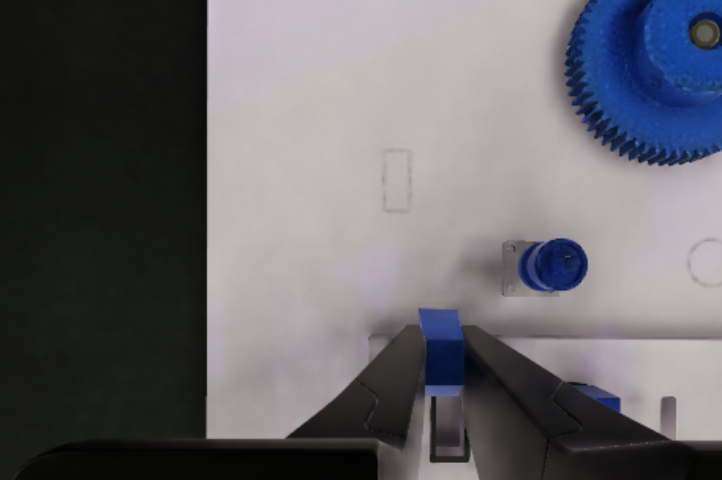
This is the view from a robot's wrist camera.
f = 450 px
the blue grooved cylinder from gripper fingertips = 35 mm
